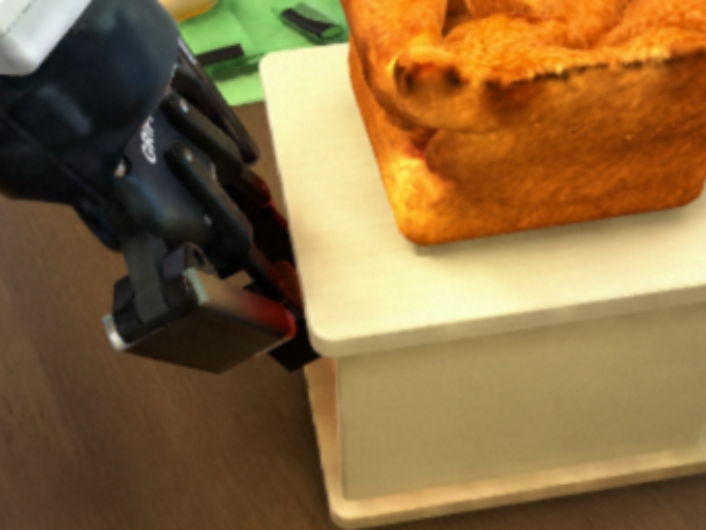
Is the surface at column 537, row 174 less than 54 centimetres out from the lens?
Answer:
Yes
Please report the distance between the lens and the surface at column 216, row 303. Answer in centimeters.
Answer:
28.3
Which is further off, the surface at column 94, row 166 or the surface at column 638, row 315?
Answer:
surface at column 638, row 315
Taking depth into account, what's the distance between the surface at column 638, row 315 and the surface at column 216, row 303? Answer in centimeters.
Answer:
13.2
